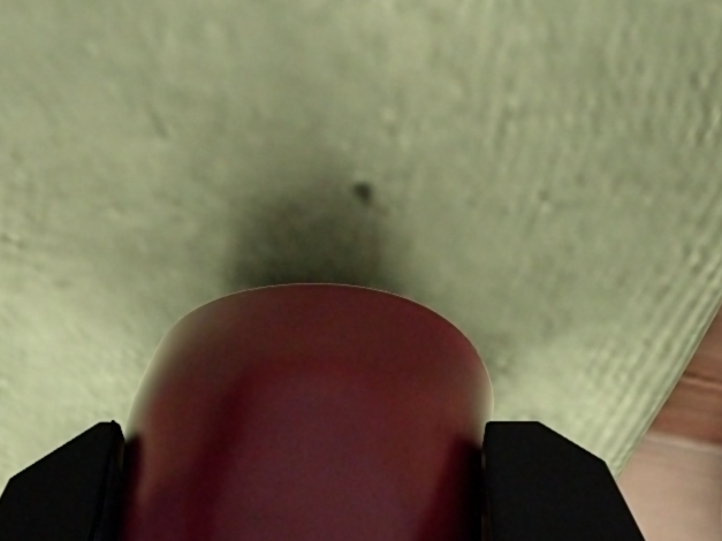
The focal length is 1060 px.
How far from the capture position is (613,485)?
99mm

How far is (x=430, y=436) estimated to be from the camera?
0.102m

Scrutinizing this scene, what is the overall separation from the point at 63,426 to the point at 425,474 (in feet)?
0.228

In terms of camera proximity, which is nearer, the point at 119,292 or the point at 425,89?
the point at 425,89

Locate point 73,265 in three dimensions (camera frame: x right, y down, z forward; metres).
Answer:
(-0.036, -0.001, 0.132)

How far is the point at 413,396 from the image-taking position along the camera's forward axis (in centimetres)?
10.3

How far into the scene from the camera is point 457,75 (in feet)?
0.366

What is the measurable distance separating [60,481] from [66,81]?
43mm

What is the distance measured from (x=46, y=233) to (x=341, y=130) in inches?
1.56

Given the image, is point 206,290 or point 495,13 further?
point 206,290

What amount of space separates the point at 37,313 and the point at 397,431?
0.059 meters

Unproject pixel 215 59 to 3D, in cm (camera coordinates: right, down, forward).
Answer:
(-1.5, -2.2, 11.2)

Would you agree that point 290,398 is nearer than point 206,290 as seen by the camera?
Yes

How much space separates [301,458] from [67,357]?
5.9 cm

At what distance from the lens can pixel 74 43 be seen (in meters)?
0.111

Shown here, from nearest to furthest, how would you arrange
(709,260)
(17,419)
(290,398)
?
(290,398)
(709,260)
(17,419)

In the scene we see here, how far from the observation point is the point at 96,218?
127 mm

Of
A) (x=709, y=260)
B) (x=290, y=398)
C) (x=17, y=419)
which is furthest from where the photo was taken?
(x=17, y=419)

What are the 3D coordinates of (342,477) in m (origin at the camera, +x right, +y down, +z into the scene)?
(-0.002, 0.018, 0.094)

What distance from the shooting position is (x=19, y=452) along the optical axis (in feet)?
0.500

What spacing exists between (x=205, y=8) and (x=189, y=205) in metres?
0.025

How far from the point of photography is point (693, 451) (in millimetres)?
161

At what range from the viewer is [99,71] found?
11.3cm
